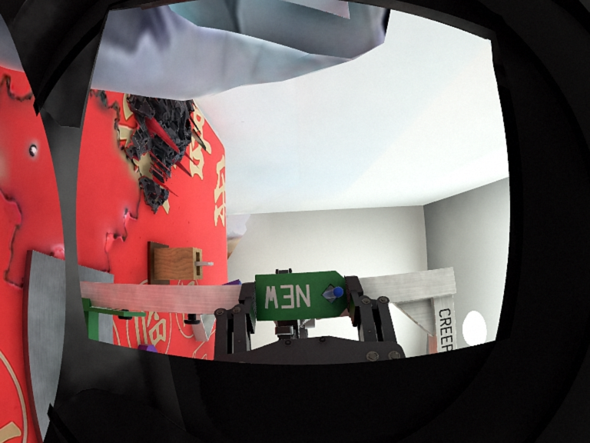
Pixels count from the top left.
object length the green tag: 58 millimetres
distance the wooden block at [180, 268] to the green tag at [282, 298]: 280 millimetres
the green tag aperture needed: 29 millimetres
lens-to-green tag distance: 168 millimetres
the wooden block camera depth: 391 millimetres
